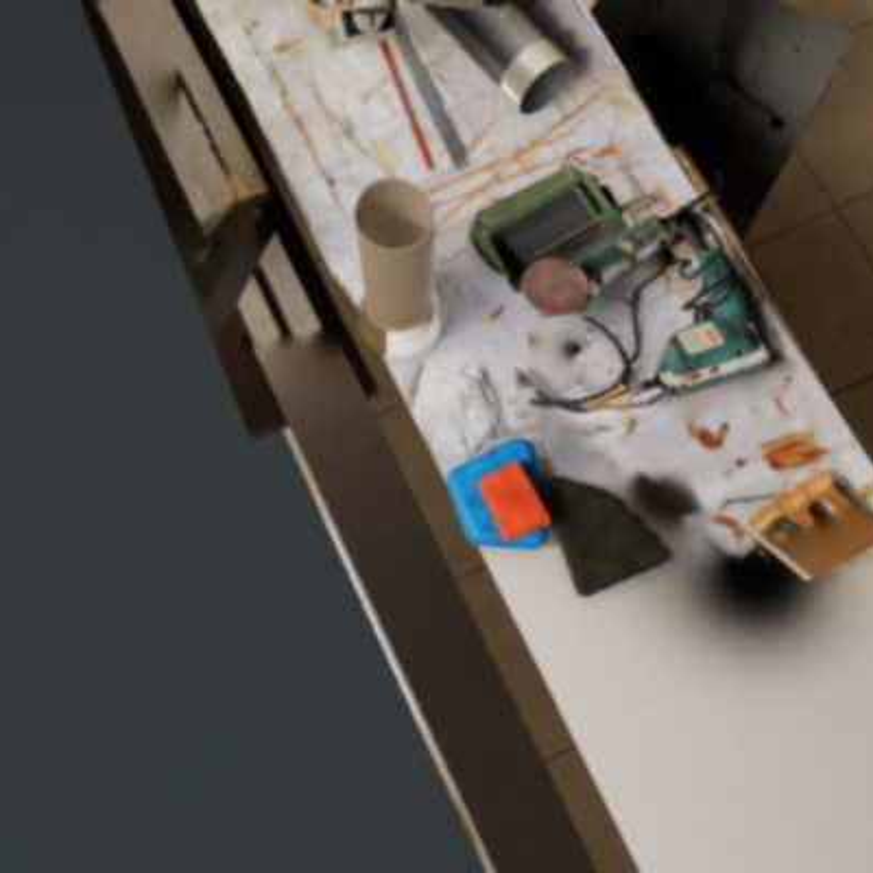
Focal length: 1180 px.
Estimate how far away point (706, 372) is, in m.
1.680
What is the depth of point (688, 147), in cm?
237.4
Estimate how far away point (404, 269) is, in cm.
153.1
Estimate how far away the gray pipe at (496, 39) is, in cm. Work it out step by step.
Physical size ≈ 10.7 cm
Endpoints: (473, 63), (523, 13)
Size in pixels = √((523 - 473)² + (63 - 13)²) = 71 px
Distance = focal length · physical size / size in pixels = 1180 · 10.7 / 71 = 177.8 cm
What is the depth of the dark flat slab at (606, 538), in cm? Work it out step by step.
Physical size ≈ 14.7 cm
Endpoints: (583, 484), (625, 580)
Size in pixels = √((625 - 583)² + (580 - 484)²) = 105 px
Distance = focal length · physical size / size in pixels = 1180 · 14.7 / 105 = 165.2 cm
